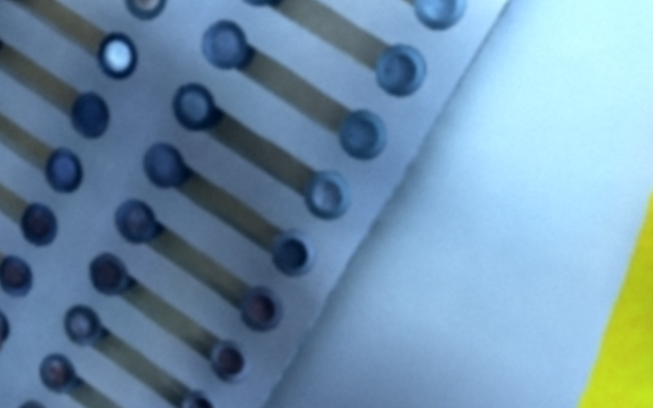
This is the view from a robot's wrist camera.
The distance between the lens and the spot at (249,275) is 17.4 cm.
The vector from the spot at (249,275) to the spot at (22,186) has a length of 6.2 cm.
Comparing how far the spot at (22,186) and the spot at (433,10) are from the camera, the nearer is the spot at (433,10).
